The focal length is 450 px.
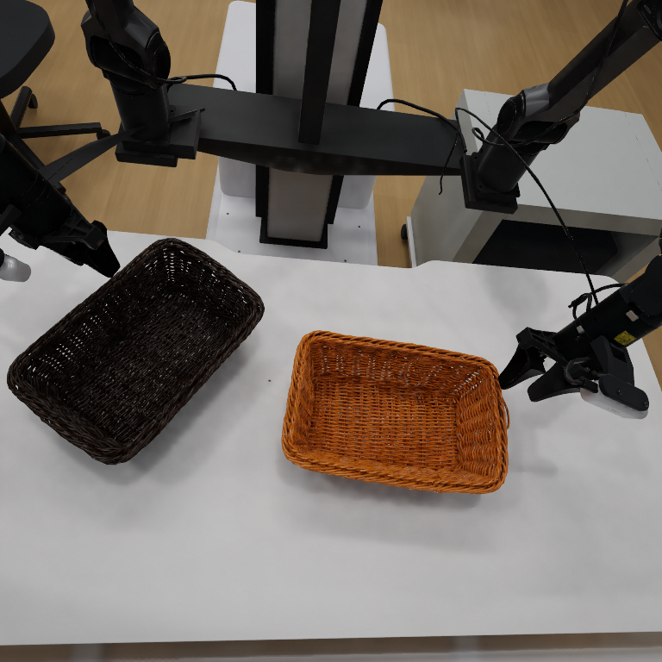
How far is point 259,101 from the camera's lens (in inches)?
34.20

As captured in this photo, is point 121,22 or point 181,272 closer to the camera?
point 121,22

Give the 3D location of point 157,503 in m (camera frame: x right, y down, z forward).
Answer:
(-0.228, 0.227, 0.594)

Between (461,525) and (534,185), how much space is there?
0.929 meters

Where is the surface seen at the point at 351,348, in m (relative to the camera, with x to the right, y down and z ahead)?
(0.030, 0.026, 0.662)

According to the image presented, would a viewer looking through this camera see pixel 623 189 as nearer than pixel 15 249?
No

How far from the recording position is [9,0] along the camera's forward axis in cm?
146.8

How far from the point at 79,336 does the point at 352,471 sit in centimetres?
41.0

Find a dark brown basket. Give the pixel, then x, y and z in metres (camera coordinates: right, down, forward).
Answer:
[61,416], at (-0.323, 0.103, 0.542)

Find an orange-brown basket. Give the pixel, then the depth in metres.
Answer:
(440,471), 0.638 metres

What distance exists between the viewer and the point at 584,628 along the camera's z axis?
0.598 meters

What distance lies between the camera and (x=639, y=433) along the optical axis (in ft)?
2.460

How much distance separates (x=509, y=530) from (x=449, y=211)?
3.305 ft

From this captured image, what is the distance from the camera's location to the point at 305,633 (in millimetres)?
551

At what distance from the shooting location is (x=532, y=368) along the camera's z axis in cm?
54.1

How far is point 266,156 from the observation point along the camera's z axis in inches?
33.81

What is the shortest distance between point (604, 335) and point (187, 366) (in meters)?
0.549

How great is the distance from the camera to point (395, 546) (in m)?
0.612

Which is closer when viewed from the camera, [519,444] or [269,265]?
[519,444]
